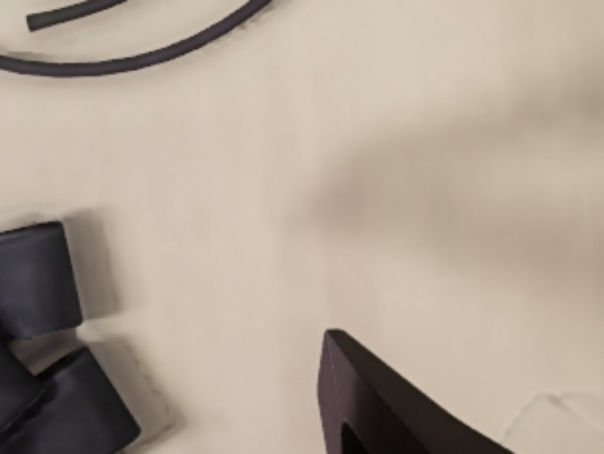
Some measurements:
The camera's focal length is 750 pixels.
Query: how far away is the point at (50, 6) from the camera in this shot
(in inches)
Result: 6.3
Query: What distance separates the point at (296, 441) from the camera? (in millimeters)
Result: 190
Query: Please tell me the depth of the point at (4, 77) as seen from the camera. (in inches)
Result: 6.3
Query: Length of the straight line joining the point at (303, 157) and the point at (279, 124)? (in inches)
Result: 0.4
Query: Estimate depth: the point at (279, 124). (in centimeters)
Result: 17.5
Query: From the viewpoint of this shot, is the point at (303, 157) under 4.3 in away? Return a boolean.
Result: False
